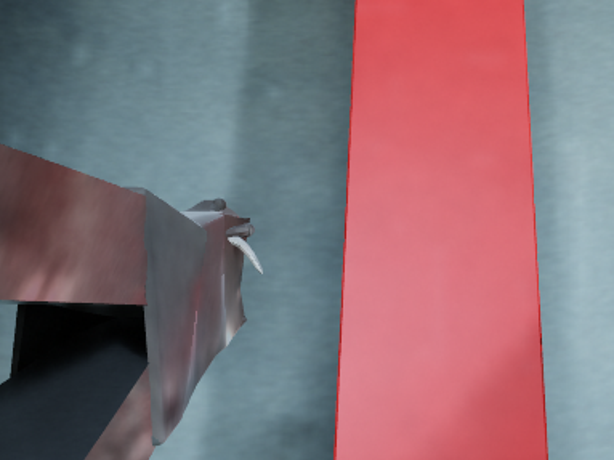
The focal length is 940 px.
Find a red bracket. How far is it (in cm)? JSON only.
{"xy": [472, 419], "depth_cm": 11.5}
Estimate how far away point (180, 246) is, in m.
0.09
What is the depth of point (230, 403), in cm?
15.0
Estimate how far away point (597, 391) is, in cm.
15.1
